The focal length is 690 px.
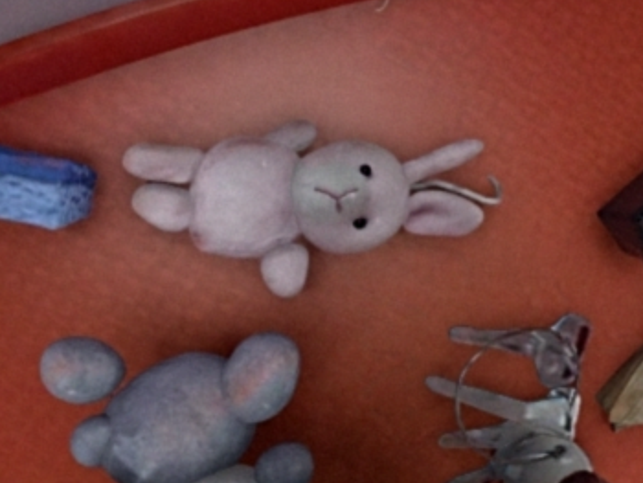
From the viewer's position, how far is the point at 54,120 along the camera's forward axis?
0.218 m

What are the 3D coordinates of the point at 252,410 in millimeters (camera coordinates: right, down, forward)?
(-16, 39, 155)

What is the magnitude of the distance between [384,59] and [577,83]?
0.067 m

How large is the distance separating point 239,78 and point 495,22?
0.287 feet

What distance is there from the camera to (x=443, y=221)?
0.214 m

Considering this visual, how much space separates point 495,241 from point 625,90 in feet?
0.234

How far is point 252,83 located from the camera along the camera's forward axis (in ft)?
0.716

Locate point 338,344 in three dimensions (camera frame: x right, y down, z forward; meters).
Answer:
(0.006, 0.035, 0.230)

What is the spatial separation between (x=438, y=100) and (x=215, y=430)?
0.128 meters

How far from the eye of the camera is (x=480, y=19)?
217mm

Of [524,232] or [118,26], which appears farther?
[524,232]

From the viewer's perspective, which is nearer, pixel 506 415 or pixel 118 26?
pixel 118 26

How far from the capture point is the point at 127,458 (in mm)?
150

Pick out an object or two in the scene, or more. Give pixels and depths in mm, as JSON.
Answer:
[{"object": "pink plush rabbit", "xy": [274, 191], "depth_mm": 200}, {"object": "gray plush animal", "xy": [210, 399], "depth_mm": 157}]

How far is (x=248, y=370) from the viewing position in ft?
0.509

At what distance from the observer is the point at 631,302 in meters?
0.230

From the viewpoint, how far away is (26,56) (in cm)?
20.2
